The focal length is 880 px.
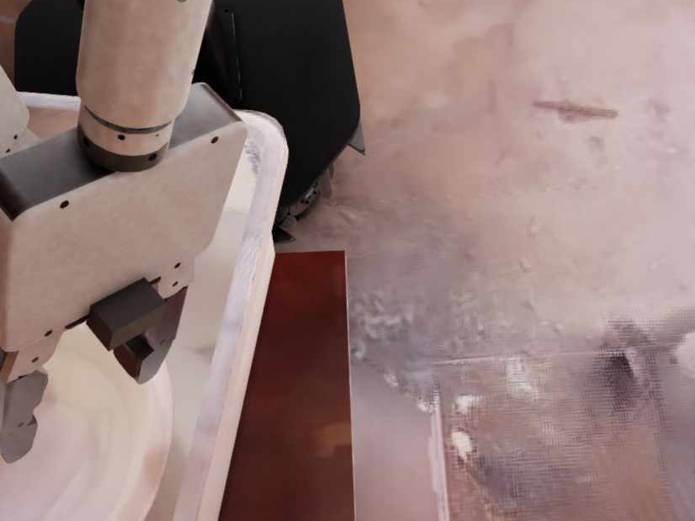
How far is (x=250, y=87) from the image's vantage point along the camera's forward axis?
1302 millimetres

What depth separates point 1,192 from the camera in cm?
41.6

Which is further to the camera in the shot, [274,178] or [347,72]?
[347,72]

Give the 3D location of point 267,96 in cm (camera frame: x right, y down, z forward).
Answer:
(-12.0, -24.4, 129.5)

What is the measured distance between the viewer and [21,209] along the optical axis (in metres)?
0.413

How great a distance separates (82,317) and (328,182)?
81.0 centimetres

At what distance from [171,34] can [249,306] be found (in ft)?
1.494

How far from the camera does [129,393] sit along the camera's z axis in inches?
34.00

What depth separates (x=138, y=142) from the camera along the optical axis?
42.9 cm

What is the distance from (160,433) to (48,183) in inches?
15.80

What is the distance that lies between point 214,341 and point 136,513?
24.3 centimetres

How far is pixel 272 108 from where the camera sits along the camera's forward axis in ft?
4.221

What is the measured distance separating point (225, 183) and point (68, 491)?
0.498m

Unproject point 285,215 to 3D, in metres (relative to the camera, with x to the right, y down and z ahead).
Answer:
(-0.099, -0.072, 1.392)

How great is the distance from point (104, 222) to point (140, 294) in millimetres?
86

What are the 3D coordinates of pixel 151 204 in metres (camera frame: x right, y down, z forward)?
(-0.110, -0.031, 0.488)

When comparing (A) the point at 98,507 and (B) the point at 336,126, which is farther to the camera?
(B) the point at 336,126

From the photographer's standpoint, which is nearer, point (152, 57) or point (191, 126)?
point (152, 57)

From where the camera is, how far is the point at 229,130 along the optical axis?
1.605 feet

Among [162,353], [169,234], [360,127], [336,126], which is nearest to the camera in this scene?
[169,234]

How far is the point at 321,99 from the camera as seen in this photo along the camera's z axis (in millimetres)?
1286

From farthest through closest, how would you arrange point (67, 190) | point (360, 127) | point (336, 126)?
1. point (360, 127)
2. point (336, 126)
3. point (67, 190)

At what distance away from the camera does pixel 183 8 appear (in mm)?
367
